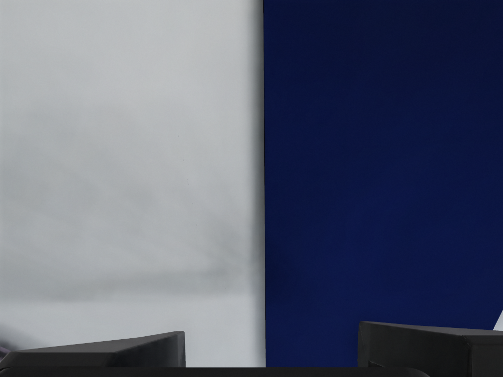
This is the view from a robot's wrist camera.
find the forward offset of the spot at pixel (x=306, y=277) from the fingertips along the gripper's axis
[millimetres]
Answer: About 18 mm.
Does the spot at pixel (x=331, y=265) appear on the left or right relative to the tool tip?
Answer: Right.
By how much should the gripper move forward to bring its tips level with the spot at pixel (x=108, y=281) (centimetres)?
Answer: About 2.3 cm.
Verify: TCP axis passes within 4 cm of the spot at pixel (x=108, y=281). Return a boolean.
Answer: False
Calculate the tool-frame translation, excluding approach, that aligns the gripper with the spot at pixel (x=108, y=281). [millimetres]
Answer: Left 52 mm, up 12 mm.
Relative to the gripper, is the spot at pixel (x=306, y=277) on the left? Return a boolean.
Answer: False
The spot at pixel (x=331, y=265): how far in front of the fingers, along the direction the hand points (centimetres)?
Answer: About 1.6 cm.
